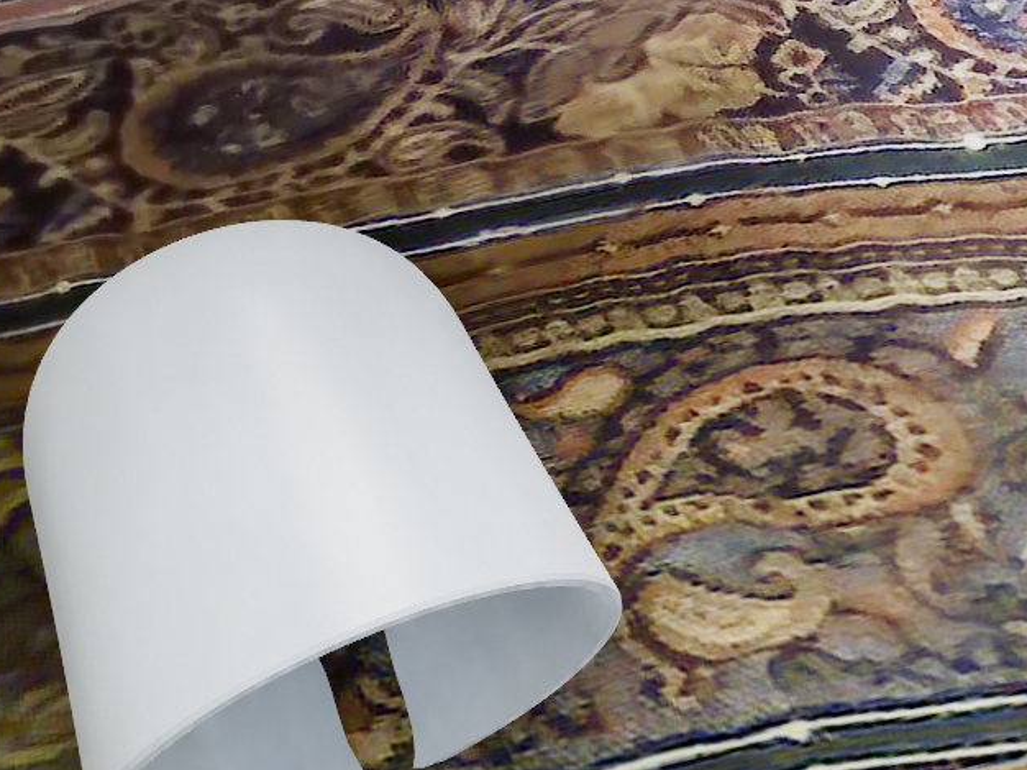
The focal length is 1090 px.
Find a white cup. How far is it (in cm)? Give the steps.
Location: (228, 394)
Edge pixels: (41, 556), (539, 458)
Size in pixels = sqrt((539 - 41)**2 + (556 - 458)**2) = 508 px
Actual size ~ 6.3 cm
Distance from the camera = focal length * actual size / size in pixels = 1090 * 6.3 / 508 = 13.5 cm
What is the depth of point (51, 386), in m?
0.142
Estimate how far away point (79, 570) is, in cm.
12.9
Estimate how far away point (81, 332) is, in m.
0.142
